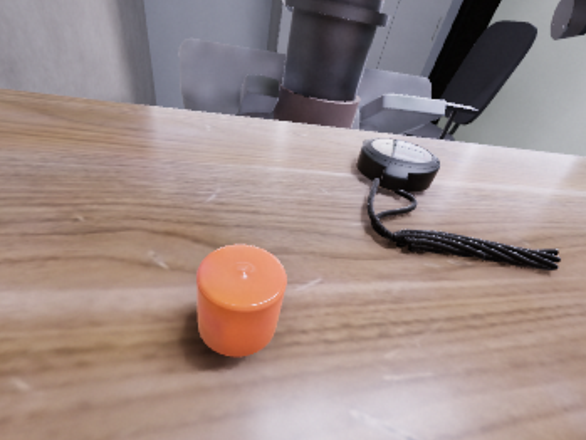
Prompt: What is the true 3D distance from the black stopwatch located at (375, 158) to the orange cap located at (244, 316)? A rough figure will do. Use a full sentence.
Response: The vector from the black stopwatch located at (375, 158) to the orange cap located at (244, 316) has a length of 16 centimeters.

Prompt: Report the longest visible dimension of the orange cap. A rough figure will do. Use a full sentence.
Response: The overall length of the orange cap works out to 3 centimeters.

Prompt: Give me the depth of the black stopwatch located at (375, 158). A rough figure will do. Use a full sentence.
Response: Seen from the camera, the black stopwatch located at (375, 158) lies at a depth of 19 centimeters.

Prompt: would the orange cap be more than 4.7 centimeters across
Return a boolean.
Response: False

